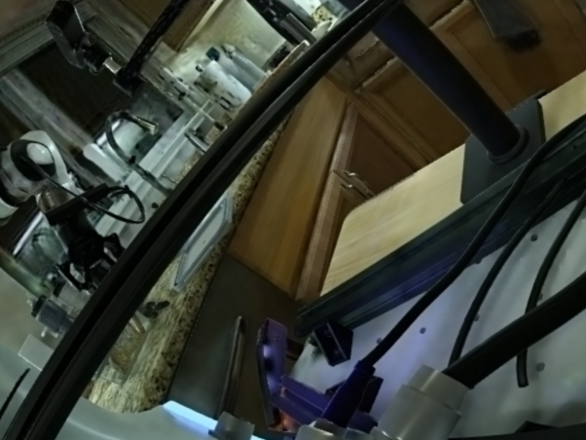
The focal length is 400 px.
1. In this picture, how far from the camera is the container lid near (193, 251)?
A. 0.788m B. 0.373m
A
2. In this picture, how far from the camera is the point at (313, 196)?
A. 1.002m B. 0.467m C. 2.146m
A
3. In this picture, how far from the camera is the point at (115, 291)?
A. 0.044m B. 0.088m C. 0.022m
B
4. In this picture, how far from the camera is the point at (544, 427)?
A. 0.089m B. 0.183m C. 0.128m
C
5. In this picture, how far from the camera is the point at (415, 134)?
A. 1.514m B. 0.719m
A
6. In this picture, how far from the camera is the point at (487, 40)?
A. 0.689m B. 1.175m
B
7. Measure the straight-line distance from the point at (415, 134) to the container lid near (193, 251).
A. 3.731m B. 2.005m C. 0.579m D. 1.078m
D
